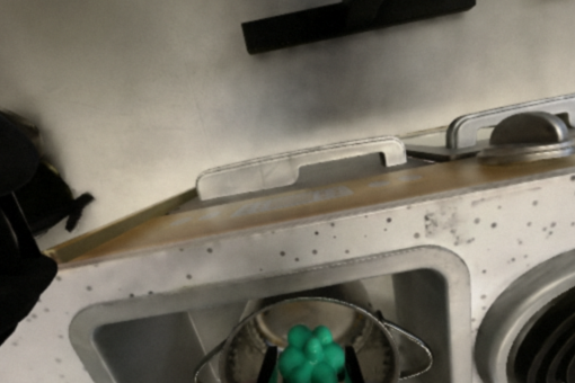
Checking: how far is the knob at x=512, y=132 from my camera right now? -> 165 millimetres
Need to know: does aligning with the knob at x=512, y=132 require a leftward move of the jaws? -> no
